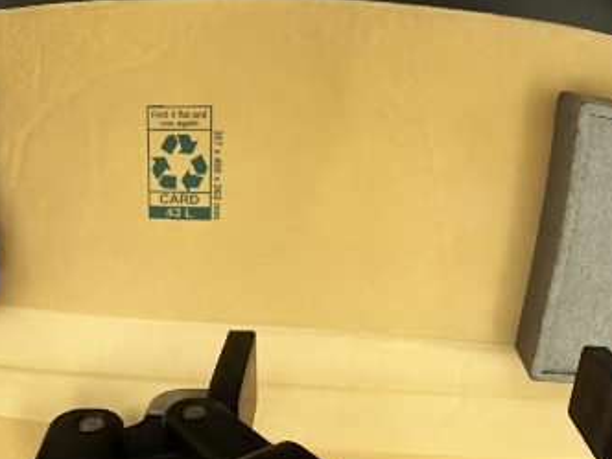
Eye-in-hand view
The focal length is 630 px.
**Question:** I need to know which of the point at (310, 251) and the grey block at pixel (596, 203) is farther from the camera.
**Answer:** I think the point at (310, 251).

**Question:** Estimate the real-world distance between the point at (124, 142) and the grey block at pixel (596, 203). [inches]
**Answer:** roughly 7.9in

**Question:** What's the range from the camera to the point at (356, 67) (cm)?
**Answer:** It's roughly 25.7cm from the lens.

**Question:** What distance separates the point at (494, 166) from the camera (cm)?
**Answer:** About 26.7cm from the camera.

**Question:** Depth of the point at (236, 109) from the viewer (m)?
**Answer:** Roughly 0.264m from the viewpoint.

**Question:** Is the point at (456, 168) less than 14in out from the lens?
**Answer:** yes

